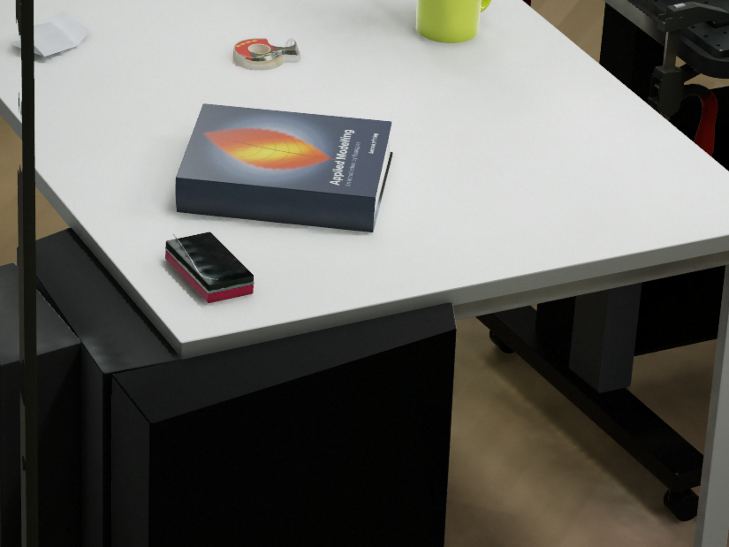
At what distance from the camera does the green mug at (441, 4) appear? Use m. Answer: 4.69 m
Tell me how far into the scene the folded paper at (66, 37) sits, measured from the camera. Use m. Answer: 4.65 m
Give the depth of point (580, 351) relative to the camera. Use m. Answer: 5.21 m
